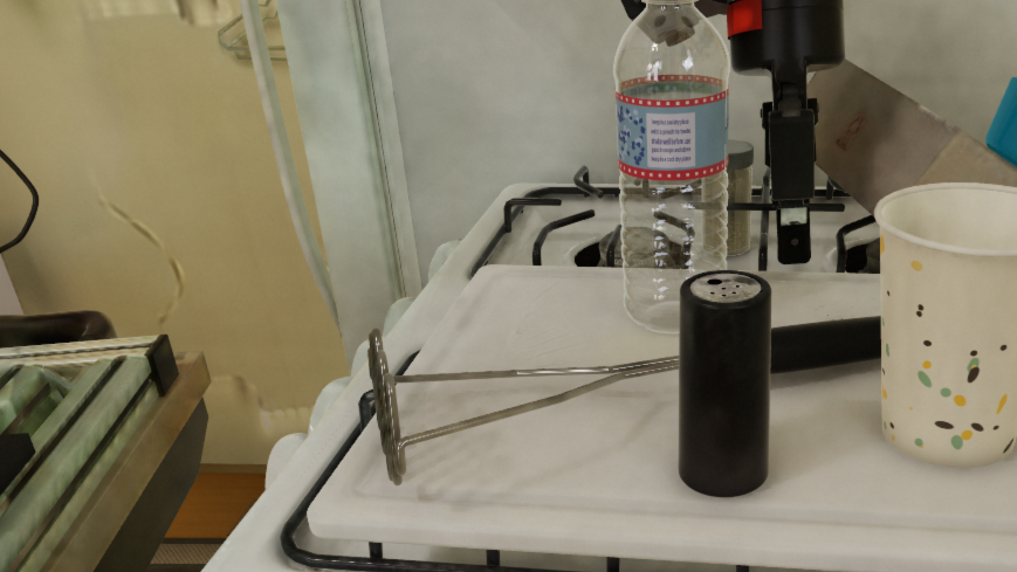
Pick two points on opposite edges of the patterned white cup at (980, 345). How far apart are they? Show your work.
True span ≈ 13.0 cm
Endpoints: (980, 183), (980, 466)
Span in pixels = 466 − 183 = 283 px
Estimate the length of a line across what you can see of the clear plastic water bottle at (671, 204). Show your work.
True span ≈ 17.7 cm
Endpoints: (671, 4), (671, 333)
Span in pixels = 333 − 4 = 329 px
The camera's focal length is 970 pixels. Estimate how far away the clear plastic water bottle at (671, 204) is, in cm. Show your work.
Depth = focal length × true span ÷ span in pixels = 970 × 17.7 ÷ 329 = 52.2 cm
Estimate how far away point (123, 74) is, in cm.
181.9
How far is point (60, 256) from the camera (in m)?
2.021
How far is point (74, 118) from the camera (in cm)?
187.2
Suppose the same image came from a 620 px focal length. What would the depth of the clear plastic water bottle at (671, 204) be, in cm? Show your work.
Depth = focal length × true span ÷ span in pixels = 620 × 17.7 ÷ 329 = 33.4 cm
